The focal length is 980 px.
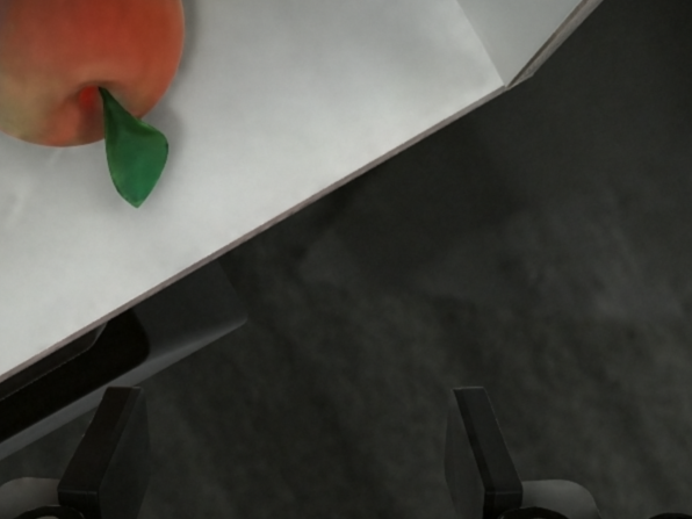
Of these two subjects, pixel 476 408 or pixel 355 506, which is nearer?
pixel 476 408

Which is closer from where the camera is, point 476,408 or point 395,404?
point 476,408

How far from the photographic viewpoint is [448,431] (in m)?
0.194

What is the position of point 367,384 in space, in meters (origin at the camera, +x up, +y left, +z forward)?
(-0.109, -0.019, 0.848)

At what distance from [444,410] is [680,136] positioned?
0.314 meters

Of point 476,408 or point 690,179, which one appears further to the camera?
point 690,179

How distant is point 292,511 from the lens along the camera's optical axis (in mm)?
845

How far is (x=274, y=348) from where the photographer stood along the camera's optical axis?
2.782 feet

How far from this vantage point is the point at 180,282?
57.3cm

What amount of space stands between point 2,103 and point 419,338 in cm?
59.6

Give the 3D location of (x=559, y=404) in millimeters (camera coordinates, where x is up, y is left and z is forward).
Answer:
(-126, -184, 849)

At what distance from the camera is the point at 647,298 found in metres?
0.852

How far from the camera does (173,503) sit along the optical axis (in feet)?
2.769

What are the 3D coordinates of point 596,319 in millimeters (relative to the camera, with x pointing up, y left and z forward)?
(-52, -217, 851)

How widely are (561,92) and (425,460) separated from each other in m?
0.340

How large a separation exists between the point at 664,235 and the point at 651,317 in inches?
2.84

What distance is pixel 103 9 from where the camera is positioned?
28.0 cm

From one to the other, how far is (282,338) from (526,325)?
0.212m

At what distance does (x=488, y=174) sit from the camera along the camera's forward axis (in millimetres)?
853

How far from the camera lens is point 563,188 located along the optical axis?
0.853 meters

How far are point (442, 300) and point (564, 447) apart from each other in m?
0.166
